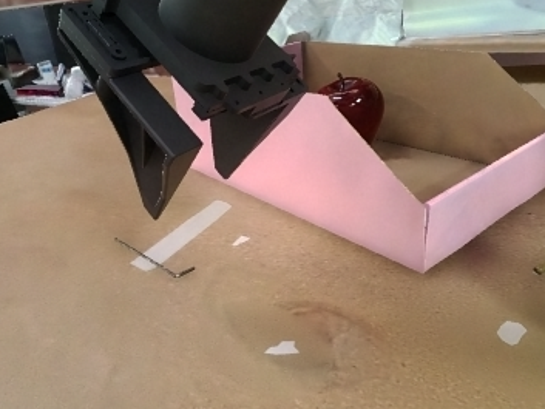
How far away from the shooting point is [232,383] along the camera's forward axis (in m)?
0.257

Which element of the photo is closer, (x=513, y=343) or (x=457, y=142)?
(x=513, y=343)

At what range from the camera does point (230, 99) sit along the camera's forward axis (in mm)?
212

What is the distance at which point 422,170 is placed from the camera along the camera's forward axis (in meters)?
0.489

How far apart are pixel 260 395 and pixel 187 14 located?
19.7cm

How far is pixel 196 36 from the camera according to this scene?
203mm

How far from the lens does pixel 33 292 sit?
32.7cm

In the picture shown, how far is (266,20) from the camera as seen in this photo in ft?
0.676

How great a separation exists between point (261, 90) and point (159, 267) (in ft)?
0.597

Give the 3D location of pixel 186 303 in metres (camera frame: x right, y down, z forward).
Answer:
(-0.062, 0.068, 0.316)

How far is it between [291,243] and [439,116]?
9.52 inches

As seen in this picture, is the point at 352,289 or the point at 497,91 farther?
the point at 497,91

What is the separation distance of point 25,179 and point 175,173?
408mm

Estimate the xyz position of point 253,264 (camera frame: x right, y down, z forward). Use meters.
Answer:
(-0.016, 0.045, 0.355)

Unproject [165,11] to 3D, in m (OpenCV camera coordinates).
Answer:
(-0.052, -0.094, 0.205)

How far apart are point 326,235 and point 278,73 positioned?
0.177 meters

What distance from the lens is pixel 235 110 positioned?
21.1 cm

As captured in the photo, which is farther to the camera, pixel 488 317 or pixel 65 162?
pixel 65 162

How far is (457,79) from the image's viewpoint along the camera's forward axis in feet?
1.583

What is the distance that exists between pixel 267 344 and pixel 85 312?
0.424 ft

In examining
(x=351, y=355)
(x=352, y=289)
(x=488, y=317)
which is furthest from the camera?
(x=352, y=289)

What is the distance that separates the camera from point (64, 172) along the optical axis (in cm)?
54.5

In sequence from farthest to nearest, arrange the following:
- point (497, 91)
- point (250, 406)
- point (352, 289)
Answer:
point (497, 91) > point (352, 289) > point (250, 406)
